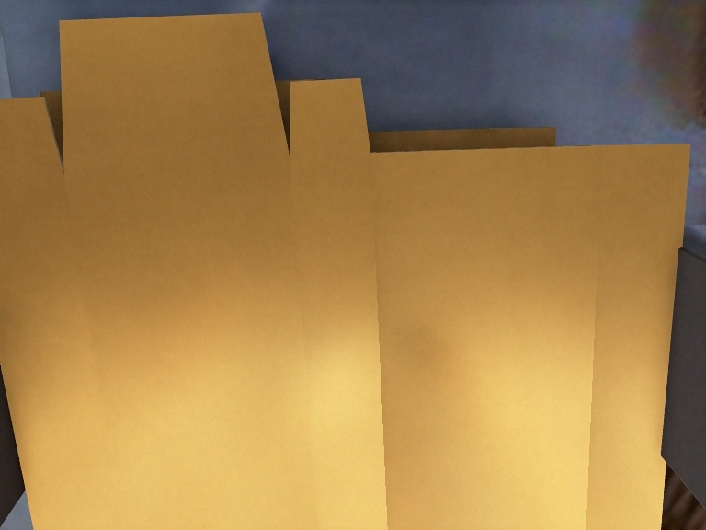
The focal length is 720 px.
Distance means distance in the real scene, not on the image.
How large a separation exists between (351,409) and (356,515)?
0.055 ft

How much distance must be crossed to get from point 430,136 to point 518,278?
0.128ft

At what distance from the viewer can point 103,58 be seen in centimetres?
8.1

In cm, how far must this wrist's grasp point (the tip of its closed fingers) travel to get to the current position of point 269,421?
1.4

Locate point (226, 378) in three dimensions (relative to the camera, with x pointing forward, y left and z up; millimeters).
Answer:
(95, 17, -15)

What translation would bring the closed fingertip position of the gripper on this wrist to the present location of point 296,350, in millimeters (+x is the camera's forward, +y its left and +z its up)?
(1, 6, 0)

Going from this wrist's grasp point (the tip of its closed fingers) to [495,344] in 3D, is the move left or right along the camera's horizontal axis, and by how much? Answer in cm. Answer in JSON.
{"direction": "right", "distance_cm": 2.0}

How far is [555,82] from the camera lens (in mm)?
132

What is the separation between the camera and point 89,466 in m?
0.093

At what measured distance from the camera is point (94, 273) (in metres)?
0.087

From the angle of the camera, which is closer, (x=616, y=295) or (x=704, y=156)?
(x=616, y=295)

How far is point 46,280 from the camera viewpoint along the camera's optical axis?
86 mm

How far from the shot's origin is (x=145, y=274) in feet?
0.291

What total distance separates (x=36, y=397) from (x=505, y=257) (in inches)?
2.39

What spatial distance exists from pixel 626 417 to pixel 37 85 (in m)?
0.111

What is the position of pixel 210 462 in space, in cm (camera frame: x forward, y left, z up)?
(9.7, 1.9, -2.7)

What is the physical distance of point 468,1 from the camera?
0.128 metres

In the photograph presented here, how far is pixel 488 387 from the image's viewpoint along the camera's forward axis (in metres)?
0.095

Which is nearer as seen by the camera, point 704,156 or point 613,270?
point 613,270

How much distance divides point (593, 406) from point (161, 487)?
2.29 inches

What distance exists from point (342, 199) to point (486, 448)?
3.9 cm

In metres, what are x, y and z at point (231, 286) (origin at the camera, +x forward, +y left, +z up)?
(0.091, 0.015, -0.003)

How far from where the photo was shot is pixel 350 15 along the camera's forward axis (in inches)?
5.01

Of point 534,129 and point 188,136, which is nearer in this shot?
point 188,136

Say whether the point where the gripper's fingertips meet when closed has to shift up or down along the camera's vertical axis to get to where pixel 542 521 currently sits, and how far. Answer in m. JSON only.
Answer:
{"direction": "down", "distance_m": 0.024}
